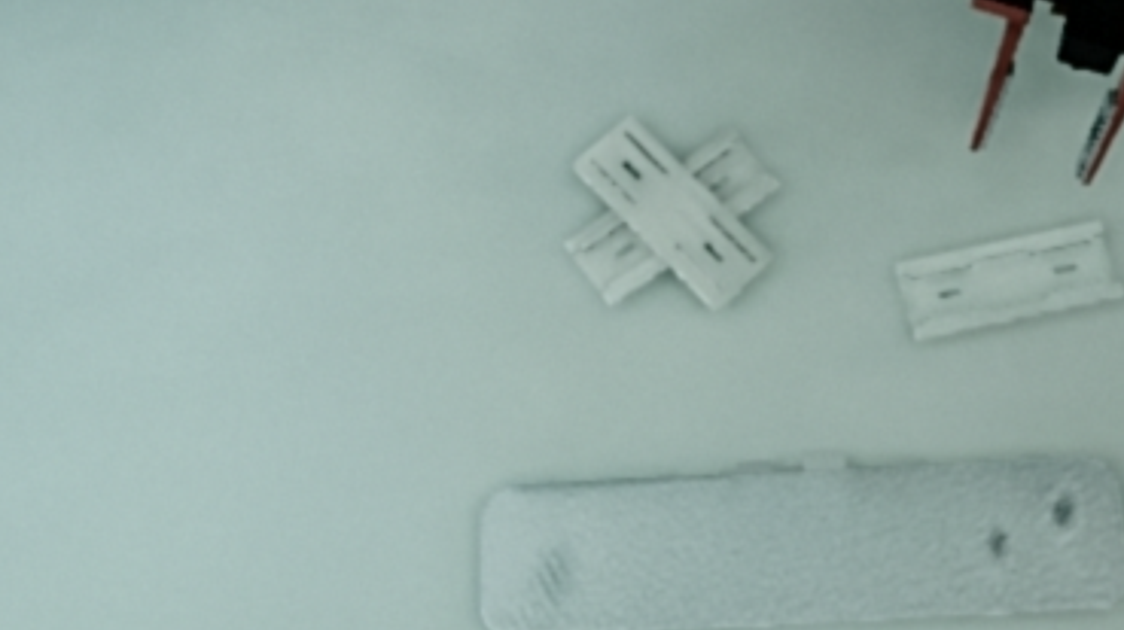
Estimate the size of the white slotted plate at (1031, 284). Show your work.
Actual size ~ 10.7 cm
Opposite edges: (905, 302), (1108, 258)
Size in the image = sqrt((1108 - 905)**2 + (302 - 258)**2) = 208 px
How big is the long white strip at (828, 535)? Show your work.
Actual size ~ 30.4 cm
Opposite edges: (482, 553), (1123, 520)
Size in the image = sqrt((1123 - 482)**2 + (553 - 520)**2) = 642 px
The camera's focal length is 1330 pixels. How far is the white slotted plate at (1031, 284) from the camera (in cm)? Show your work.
Distance = focal length * actual size / size in the image = 1330 * 10.7 / 208 = 68.4 cm
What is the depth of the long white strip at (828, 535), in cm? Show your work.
Distance = focal length * actual size / size in the image = 1330 * 30.4 / 642 = 63.0 cm
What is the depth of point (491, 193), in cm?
68.7
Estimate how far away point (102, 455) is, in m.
0.647
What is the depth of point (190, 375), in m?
0.658
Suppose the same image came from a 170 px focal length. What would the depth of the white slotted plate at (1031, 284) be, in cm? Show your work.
Distance = focal length * actual size / size in the image = 170 * 10.7 / 208 = 8.7 cm
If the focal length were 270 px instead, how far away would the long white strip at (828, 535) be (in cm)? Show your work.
Distance = focal length * actual size / size in the image = 270 * 30.4 / 642 = 12.8 cm
